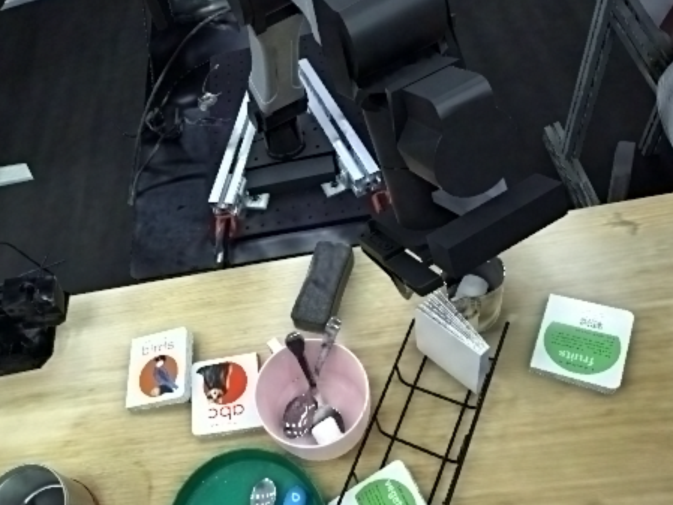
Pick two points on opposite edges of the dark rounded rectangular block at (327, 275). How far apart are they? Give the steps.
True span ≈ 13.0 cm
Endpoints: (307, 331), (340, 242)
Span in pixels = √((340 − 307)² + (331 − 242)²) = 95 px
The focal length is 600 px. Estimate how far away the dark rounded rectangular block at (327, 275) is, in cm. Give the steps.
Distance from the camera = focal length × true span / span in pixels = 600 × 13.0 / 95 = 82.1 cm
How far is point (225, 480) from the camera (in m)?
0.708
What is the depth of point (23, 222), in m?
2.156
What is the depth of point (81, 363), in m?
0.852
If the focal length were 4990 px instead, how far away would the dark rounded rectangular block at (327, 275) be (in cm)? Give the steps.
Distance from the camera = focal length × true span / span in pixels = 4990 × 13.0 / 95 = 682.8 cm
